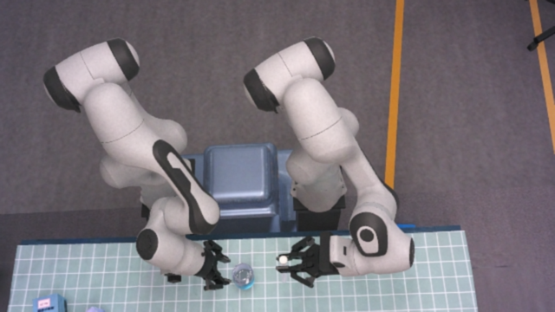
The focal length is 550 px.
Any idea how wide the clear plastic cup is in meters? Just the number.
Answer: 0.07
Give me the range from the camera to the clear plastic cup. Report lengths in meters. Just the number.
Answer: 1.72
